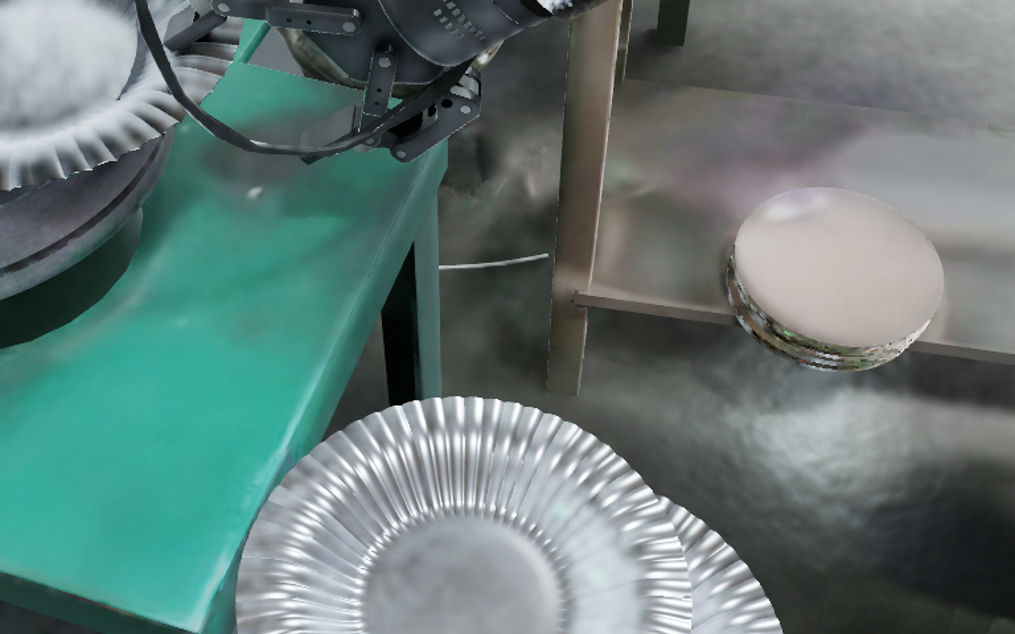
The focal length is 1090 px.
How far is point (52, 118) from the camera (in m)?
0.517
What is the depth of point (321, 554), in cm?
53.8
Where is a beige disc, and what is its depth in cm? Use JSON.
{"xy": [855, 254], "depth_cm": 123.5}
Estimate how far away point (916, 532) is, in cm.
135.3
